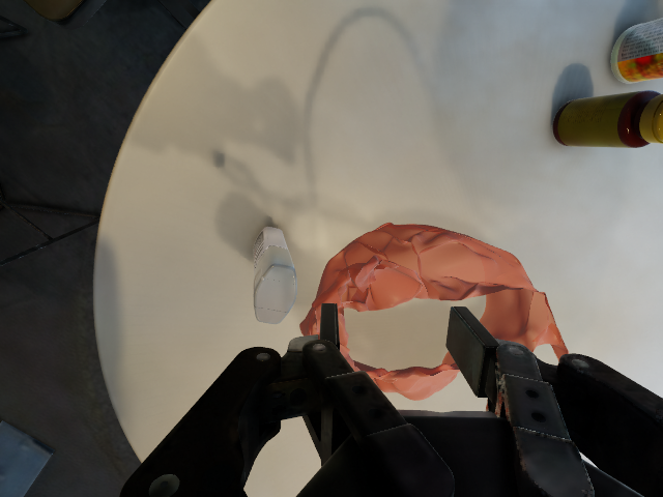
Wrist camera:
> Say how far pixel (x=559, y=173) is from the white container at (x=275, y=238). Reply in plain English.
That's roughly 333 millimetres.
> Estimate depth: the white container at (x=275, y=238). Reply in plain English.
About 311 millimetres.
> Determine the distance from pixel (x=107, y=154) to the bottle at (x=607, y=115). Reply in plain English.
approx 1423 millimetres
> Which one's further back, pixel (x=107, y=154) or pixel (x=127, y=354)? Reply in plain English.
Pixel (x=107, y=154) is deeper.
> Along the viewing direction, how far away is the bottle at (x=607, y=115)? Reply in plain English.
The depth is 325 millimetres.
